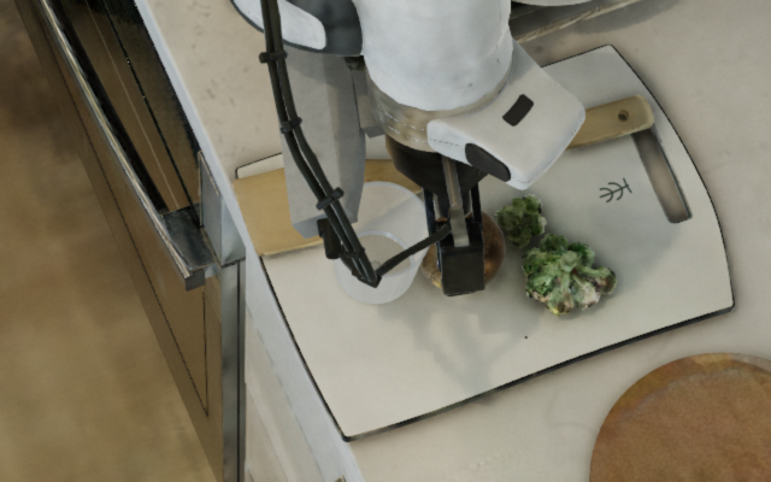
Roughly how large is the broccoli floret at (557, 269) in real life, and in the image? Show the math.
Real span ≈ 5.6 cm
Edges: (537, 247), (591, 306)
Span in the image = √((591 − 537)² + (306 − 247)²) = 80 px
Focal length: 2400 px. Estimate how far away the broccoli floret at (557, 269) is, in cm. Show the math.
Depth = focal length × real span ÷ span in the image = 2400 × 5.6 ÷ 80 = 168.0 cm
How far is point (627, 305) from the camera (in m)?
1.64
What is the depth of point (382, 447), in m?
1.59
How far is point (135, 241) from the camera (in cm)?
234.1
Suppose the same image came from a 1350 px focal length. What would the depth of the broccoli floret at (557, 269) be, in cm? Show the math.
Depth = focal length × real span ÷ span in the image = 1350 × 5.6 ÷ 80 = 94.5 cm
